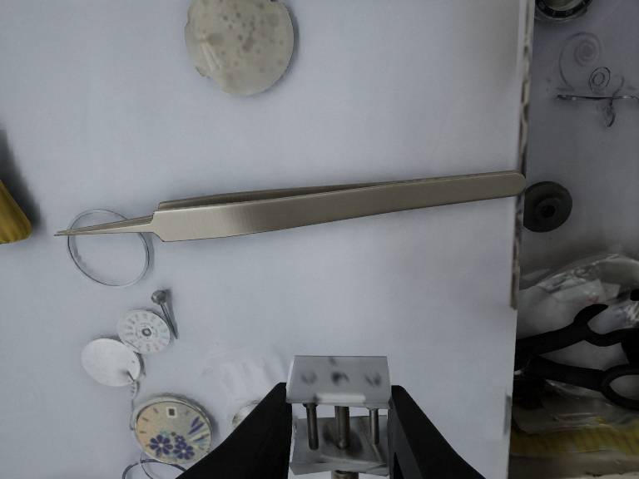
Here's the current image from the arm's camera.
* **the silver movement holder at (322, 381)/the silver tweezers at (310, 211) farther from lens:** silver tweezers
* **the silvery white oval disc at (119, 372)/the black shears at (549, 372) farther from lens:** black shears
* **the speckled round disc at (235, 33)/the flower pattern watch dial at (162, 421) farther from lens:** flower pattern watch dial
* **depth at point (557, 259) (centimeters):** 32.9
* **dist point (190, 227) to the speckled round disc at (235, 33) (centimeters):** 5.3
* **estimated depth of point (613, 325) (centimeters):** 32.5
